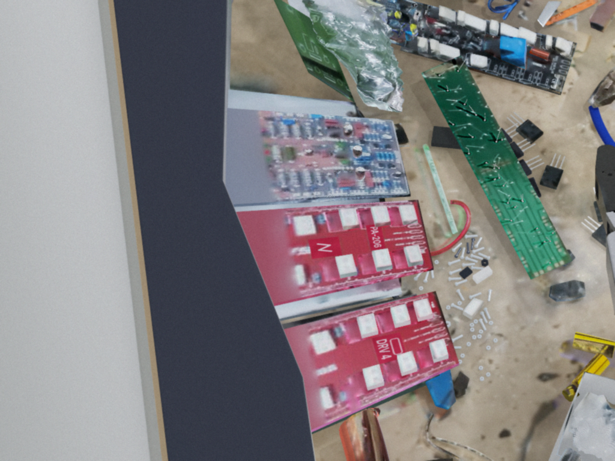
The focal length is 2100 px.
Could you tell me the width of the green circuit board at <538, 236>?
About 5 cm
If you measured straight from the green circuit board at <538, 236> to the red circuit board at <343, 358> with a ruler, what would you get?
About 28 cm
